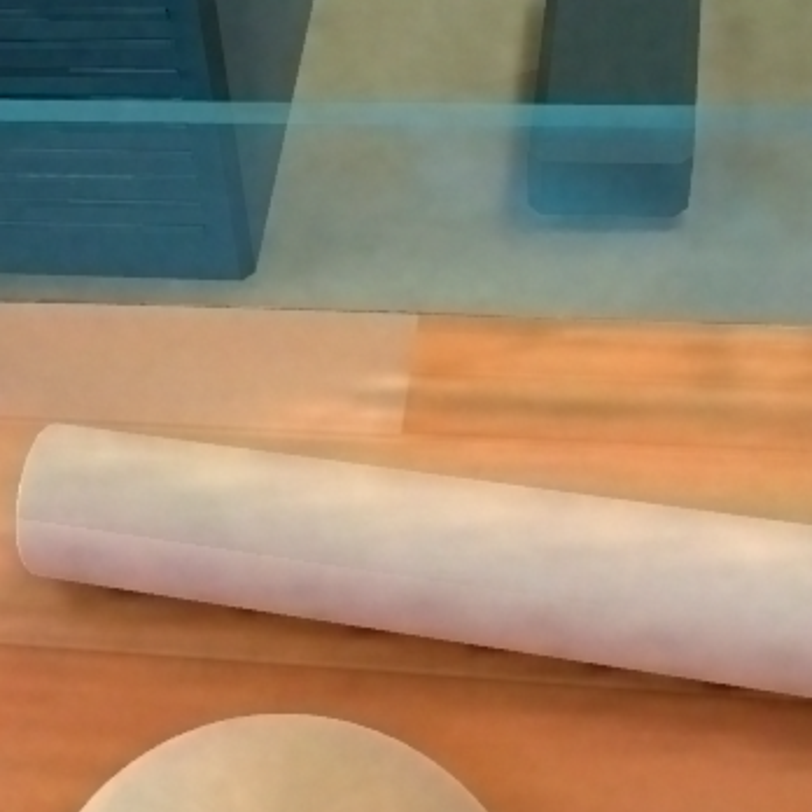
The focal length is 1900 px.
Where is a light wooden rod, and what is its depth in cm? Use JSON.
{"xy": [586, 586], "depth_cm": 17.5}
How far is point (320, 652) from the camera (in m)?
0.192
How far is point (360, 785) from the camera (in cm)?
13.8
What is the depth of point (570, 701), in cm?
18.5
